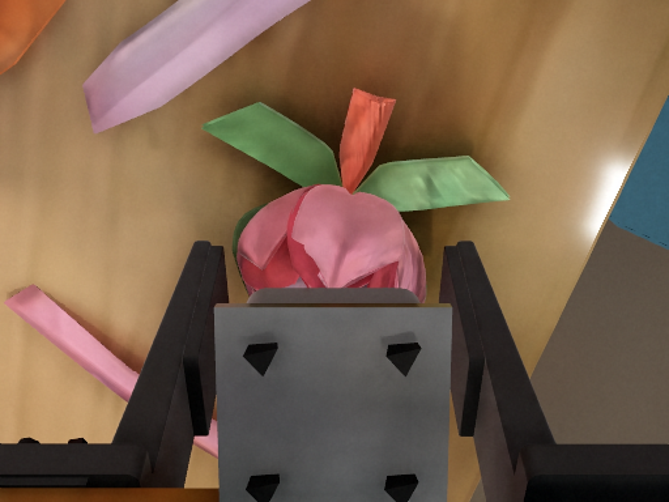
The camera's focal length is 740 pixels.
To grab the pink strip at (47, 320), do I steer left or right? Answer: Left
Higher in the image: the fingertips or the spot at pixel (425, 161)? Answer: The spot at pixel (425, 161)
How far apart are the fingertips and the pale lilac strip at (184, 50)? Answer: 67 millimeters
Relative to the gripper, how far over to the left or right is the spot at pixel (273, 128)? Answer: 14 millimeters left
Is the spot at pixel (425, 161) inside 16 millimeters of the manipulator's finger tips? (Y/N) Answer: N
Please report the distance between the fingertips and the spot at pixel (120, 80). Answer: 73 millimeters
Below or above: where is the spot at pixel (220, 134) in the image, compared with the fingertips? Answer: Above
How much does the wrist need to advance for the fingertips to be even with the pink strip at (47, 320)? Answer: 20 millimeters
